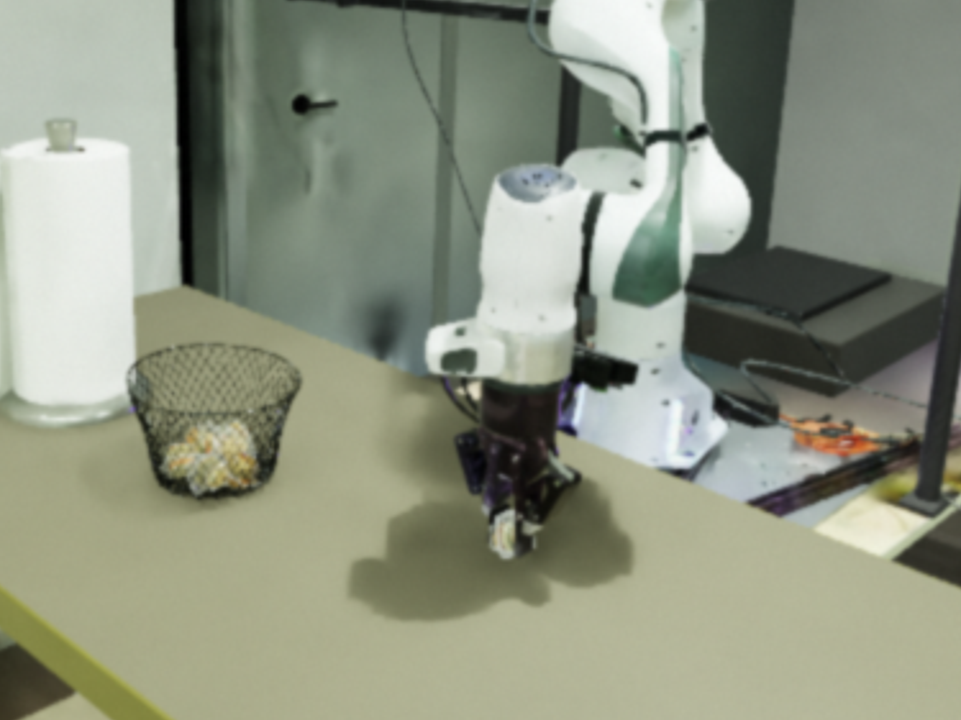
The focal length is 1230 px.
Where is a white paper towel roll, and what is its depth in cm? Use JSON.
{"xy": [78, 234], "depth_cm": 136.9}
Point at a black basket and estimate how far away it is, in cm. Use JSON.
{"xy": [160, 475], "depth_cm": 126.3}
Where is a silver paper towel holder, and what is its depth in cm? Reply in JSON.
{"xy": [67, 413], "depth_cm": 141.0}
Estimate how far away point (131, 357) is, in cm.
147.4
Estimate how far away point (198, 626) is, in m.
1.04
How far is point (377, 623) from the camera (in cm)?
105.5
